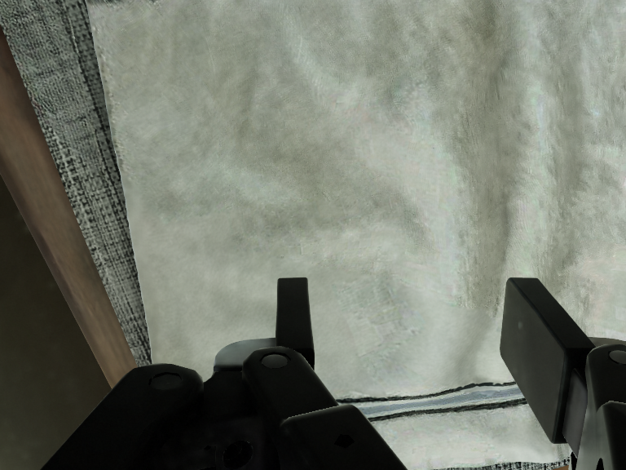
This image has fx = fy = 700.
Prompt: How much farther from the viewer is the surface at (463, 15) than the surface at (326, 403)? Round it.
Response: 19 centimeters, approximately.

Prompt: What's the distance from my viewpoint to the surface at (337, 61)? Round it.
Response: Approximately 30 centimeters.

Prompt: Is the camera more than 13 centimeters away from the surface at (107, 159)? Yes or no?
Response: Yes

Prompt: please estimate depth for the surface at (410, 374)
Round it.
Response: That's 36 centimeters.

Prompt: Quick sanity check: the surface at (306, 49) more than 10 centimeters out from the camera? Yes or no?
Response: Yes

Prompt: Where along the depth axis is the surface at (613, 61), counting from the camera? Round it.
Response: Roughly 32 centimeters from the viewpoint.

